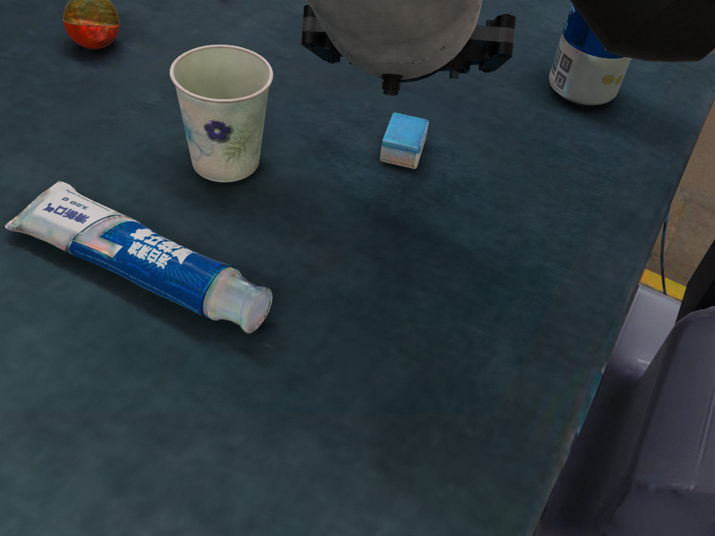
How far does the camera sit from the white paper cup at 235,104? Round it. That's 0.52 m.
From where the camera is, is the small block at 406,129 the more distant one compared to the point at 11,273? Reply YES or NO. YES
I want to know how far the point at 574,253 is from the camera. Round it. It's roughly 0.56 m from the lens.
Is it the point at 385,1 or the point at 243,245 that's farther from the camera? The point at 243,245 lies farther out.
